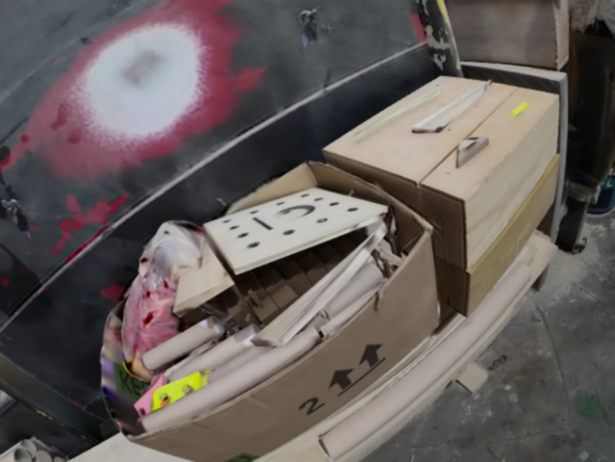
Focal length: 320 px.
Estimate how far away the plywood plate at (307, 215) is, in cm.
30.6
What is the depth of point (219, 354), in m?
0.26
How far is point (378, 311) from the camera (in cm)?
23.2
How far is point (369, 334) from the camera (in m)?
0.24
